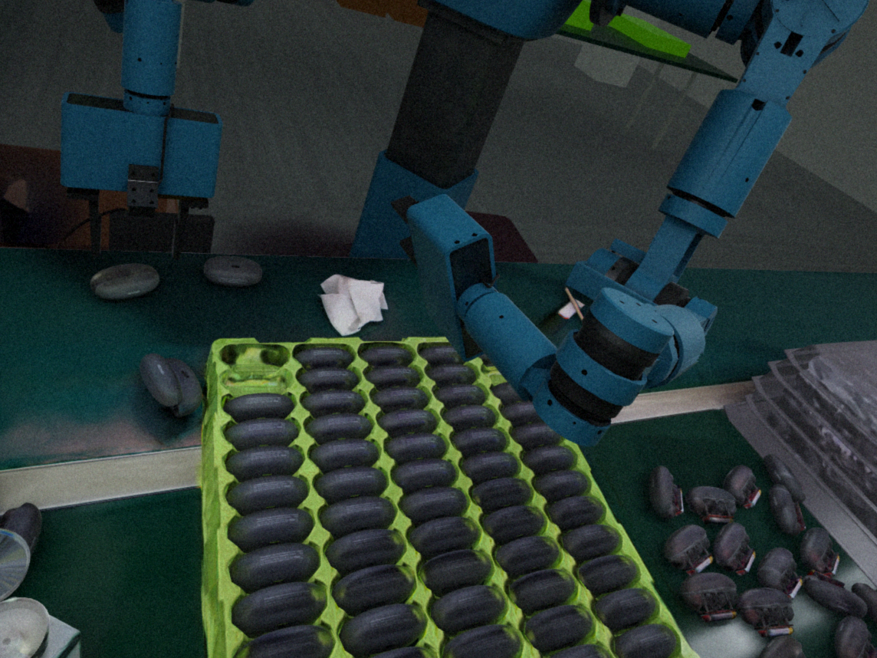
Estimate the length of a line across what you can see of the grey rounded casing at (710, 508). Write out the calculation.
Actual size: about 4.2 cm
Endpoints: (710, 486), (710, 524)
Size in the image = 524 - 486 = 38 px
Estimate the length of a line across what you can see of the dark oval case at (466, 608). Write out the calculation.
Actual size: about 6.5 cm
Endpoints: (433, 619), (504, 597)
Size in the image = sqrt((504 - 433)^2 + (619 - 597)^2) = 74 px
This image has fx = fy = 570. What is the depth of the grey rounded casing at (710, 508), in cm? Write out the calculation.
Depth = focal length * actual size / size in the image = 570 * 4.2 / 38 = 63.0 cm
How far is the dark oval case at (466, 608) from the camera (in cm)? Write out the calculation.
Depth = focal length * actual size / size in the image = 570 * 6.5 / 74 = 50.1 cm
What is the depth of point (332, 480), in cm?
52.2
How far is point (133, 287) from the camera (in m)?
0.647
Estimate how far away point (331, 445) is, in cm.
55.0
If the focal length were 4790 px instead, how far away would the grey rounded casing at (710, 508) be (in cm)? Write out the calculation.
Depth = focal length * actual size / size in the image = 4790 * 4.2 / 38 = 529.4 cm
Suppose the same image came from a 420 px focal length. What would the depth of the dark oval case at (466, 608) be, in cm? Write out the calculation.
Depth = focal length * actual size / size in the image = 420 * 6.5 / 74 = 36.9 cm
